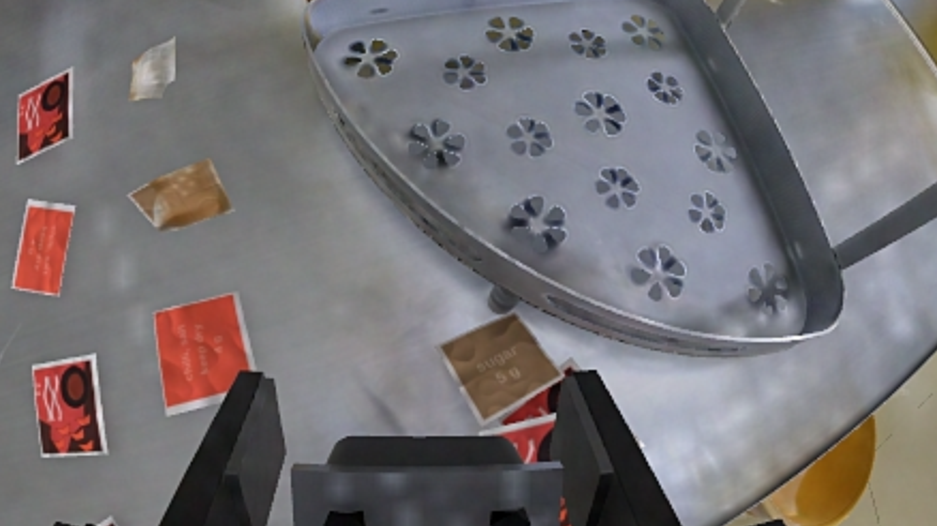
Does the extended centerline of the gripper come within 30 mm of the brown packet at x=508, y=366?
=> no
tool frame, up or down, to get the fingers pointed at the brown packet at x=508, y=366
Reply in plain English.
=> In the gripper frame, pointing straight at the brown packet at x=508, y=366 requires the gripper to move down.
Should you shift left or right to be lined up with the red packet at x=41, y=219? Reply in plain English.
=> The red packet at x=41, y=219 is positioned to the gripper's left.
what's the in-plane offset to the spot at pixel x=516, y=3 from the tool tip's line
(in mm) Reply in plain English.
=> In the wrist camera view, aligning the jaws with the spot at pixel x=516, y=3 takes a move of 59 mm right and 118 mm up.
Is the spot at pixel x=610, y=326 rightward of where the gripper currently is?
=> yes
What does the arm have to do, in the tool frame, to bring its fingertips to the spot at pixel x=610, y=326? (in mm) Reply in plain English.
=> In the tool frame, the offset from the fingertips to the spot at pixel x=610, y=326 is 86 mm right, 23 mm down and 87 mm forward.
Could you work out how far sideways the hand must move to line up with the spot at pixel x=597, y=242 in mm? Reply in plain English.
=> To be in line with the spot at pixel x=597, y=242, the fingertips should slide 84 mm right.
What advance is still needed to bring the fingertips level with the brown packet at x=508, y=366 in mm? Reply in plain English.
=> The forward offset of the brown packet at x=508, y=366 from the gripper's fingertips along the approach axis is 99 mm.
